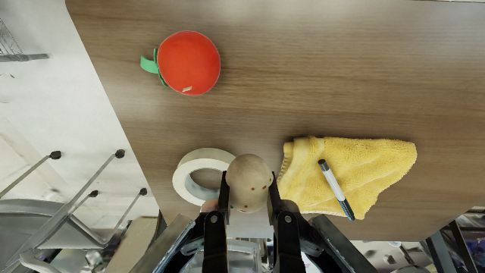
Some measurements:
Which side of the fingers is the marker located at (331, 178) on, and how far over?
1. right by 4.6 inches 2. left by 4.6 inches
1.
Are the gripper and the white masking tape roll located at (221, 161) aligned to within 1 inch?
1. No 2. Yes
1.
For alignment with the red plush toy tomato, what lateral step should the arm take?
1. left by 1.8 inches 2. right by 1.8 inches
1.
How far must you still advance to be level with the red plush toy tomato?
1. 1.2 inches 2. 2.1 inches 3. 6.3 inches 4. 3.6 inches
1.
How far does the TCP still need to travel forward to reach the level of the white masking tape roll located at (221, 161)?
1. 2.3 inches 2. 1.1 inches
1.
